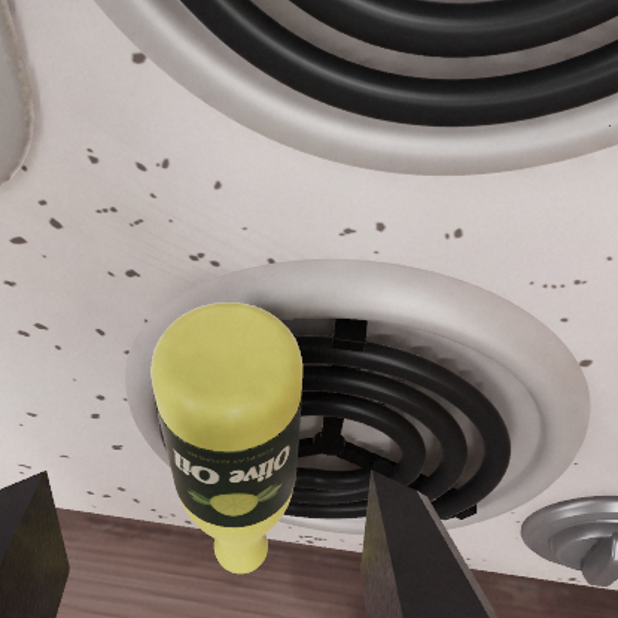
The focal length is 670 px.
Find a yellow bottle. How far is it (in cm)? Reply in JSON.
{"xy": [216, 353], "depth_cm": 13.8}
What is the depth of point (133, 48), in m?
0.122
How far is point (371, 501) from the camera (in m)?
0.114
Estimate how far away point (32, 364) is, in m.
0.210
